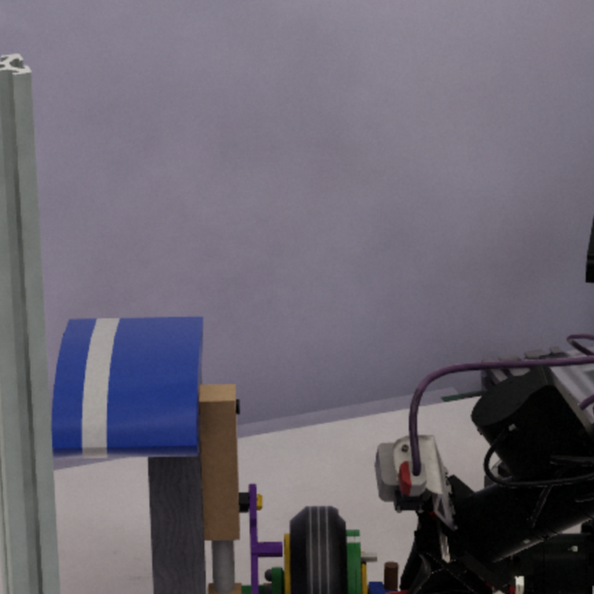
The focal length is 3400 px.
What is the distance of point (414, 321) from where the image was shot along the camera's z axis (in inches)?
141.45

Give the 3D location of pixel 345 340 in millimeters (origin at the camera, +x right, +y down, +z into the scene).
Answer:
(50, 46, 3574)

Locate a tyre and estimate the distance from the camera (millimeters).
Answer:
(314,579), 2852 millimeters

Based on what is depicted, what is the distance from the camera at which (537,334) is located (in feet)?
11.976

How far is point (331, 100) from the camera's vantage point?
135.90 inches

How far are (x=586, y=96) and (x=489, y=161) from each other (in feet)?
0.403

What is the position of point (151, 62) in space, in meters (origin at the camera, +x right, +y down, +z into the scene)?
(-0.144, -0.232, 3.368)

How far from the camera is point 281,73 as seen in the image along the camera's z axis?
11.222ft

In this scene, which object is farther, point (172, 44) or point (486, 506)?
point (172, 44)

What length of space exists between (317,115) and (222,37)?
0.458ft

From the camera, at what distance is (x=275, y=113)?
3436mm

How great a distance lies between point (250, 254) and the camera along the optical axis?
349.4 centimetres

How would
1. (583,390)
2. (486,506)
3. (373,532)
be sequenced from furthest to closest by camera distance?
(583,390) → (373,532) → (486,506)

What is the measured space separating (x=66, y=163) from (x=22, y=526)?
1369 millimetres

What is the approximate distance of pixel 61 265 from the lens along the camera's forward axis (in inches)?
134.92

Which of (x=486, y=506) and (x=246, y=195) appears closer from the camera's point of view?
(x=486, y=506)

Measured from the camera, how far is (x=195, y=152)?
3425 mm

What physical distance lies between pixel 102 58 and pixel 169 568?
656mm
